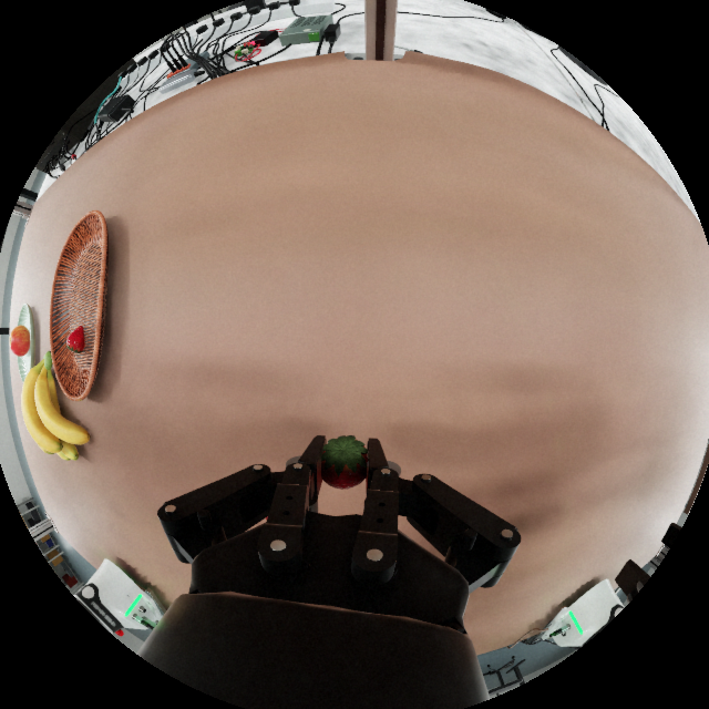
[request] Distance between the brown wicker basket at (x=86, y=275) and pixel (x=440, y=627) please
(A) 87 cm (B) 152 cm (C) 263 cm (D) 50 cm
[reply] D
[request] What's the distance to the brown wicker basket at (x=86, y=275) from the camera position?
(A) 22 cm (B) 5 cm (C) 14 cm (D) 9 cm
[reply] A
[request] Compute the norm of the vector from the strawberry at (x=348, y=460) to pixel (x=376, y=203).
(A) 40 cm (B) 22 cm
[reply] B
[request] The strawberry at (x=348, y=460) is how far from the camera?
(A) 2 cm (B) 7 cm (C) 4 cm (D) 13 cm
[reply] D
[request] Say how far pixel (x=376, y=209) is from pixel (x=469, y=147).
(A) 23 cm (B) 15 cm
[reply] B
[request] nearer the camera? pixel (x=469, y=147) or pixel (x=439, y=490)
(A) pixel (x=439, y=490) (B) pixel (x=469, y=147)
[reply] A
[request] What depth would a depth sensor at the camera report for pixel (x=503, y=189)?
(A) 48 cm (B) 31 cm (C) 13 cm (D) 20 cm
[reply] D
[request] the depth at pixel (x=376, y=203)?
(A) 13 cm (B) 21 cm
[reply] B
